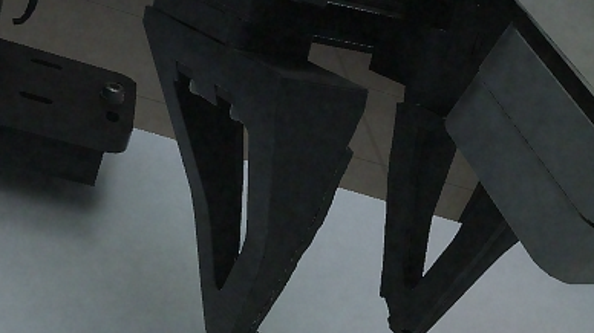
[request] Camera distance of the spot at (558, 35)?
[reply] 14.2 cm
[request] From the camera's point of view, is the spot at (254, 71) or the spot at (495, 326) farther away?
[reply] the spot at (495, 326)
[request] Estimate the distance that separates the spot at (20, 182) and the spot at (94, 275).
[reply] 7.4 cm
